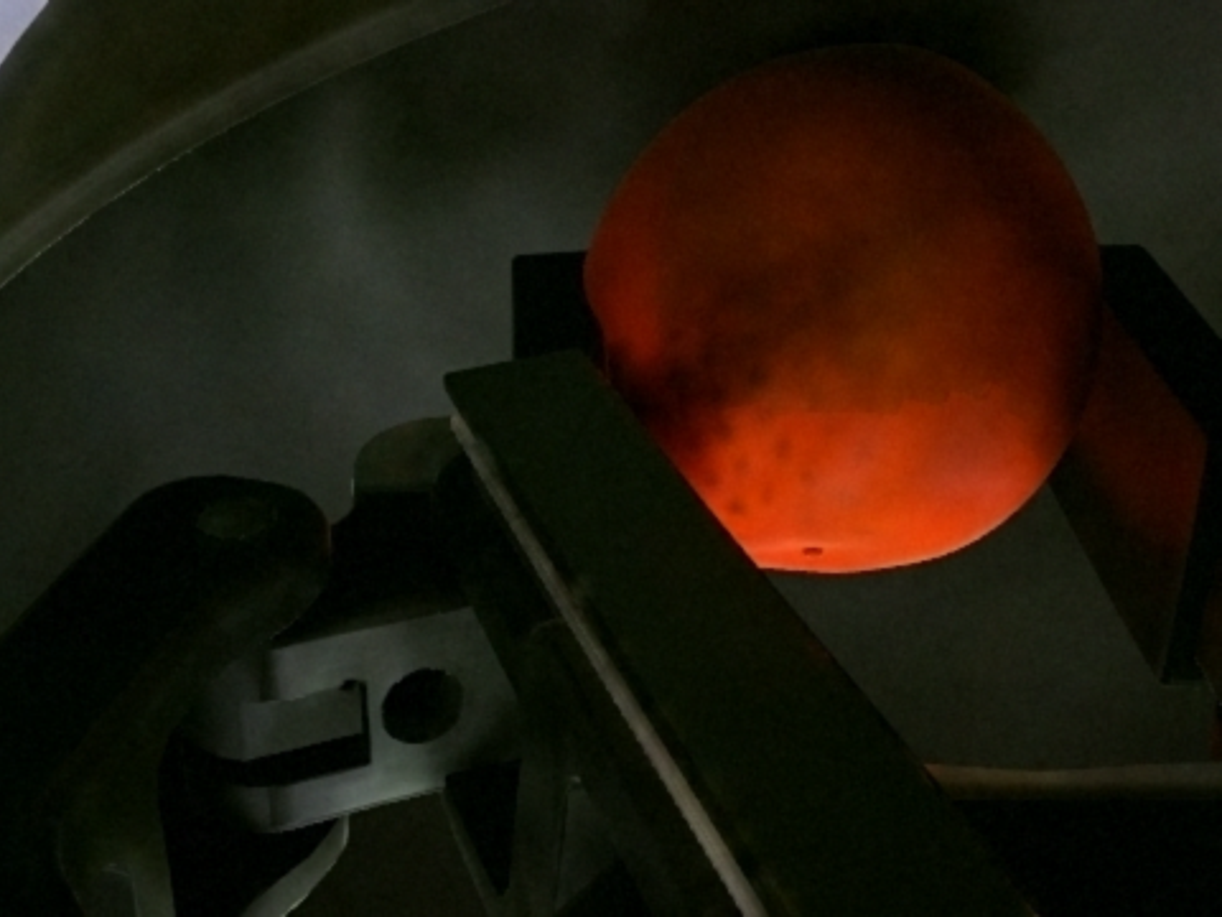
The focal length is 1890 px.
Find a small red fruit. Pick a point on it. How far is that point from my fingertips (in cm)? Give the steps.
Where the fingertips would meet: at (813, 345), depth ≈ 17.1 cm
Small red fruit: at (945, 357), depth ≈ 13.7 cm
Ahead = object depth - fingertip depth = 13.7 - 17.1 = -3.4 cm
Right of the fingertips ≈ 0.2 cm
Down from the fingertips ≈ 0.3 cm
Total distance = sqrt(ahead^2 + right^2 + down^2) = sqrt((-3.4)^2 + 0.2^2 + 0.3^2) = 3.4 cm
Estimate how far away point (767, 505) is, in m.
0.142
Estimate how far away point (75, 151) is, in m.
0.094
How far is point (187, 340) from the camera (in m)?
0.185
